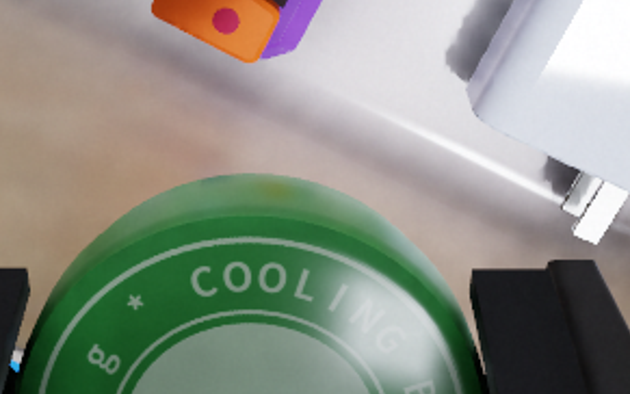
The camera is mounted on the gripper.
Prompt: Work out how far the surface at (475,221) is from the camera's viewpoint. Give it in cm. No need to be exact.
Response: 25

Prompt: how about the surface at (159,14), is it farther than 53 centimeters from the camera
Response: no

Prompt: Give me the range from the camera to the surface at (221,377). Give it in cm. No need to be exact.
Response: 11

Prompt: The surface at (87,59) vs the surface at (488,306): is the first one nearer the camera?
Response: no

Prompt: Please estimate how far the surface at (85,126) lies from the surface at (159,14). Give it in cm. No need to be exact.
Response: 3

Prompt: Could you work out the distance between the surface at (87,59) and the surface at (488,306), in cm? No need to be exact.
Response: 14

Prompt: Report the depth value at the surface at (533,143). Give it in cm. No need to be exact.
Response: 23

